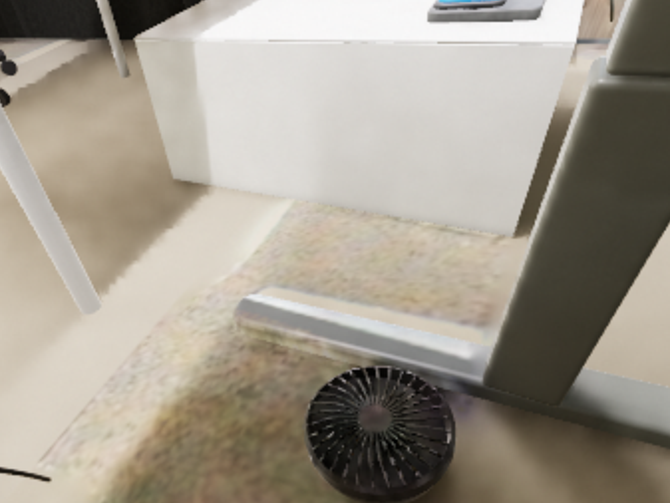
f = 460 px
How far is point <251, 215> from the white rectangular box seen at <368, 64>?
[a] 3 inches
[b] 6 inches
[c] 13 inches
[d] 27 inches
[c]
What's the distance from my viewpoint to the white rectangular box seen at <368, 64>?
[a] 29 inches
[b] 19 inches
[a]
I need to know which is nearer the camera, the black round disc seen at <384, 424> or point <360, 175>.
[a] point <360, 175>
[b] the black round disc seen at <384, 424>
[b]
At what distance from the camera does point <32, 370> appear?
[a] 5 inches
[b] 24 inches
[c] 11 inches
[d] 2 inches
[b]
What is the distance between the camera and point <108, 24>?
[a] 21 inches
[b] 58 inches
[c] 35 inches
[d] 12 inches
[b]
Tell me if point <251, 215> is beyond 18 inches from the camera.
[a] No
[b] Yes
[b]
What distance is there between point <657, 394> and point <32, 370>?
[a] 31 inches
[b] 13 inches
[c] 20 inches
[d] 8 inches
[a]
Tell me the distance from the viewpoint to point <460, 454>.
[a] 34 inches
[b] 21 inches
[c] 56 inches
[b]
